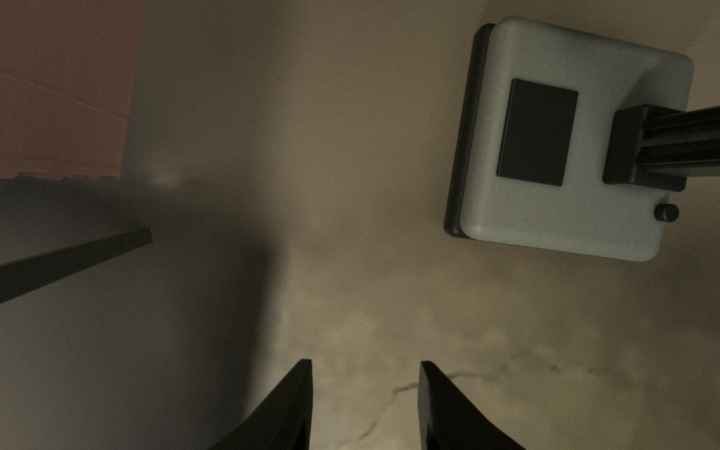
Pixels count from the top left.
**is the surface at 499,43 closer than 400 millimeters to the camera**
no

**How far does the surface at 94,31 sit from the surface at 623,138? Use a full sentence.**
The segment joining the surface at 623,138 and the surface at 94,31 has a length of 1026 millimeters.

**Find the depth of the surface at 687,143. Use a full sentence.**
The estimated depth of the surface at 687,143 from the camera is 746 millimeters.

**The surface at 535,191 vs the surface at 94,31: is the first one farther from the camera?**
yes

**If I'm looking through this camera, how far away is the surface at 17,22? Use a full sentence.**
Relative to the camera, the surface at 17,22 sits at a depth of 556 millimeters.

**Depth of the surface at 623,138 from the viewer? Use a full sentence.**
The range from the camera to the surface at 623,138 is 875 millimeters.

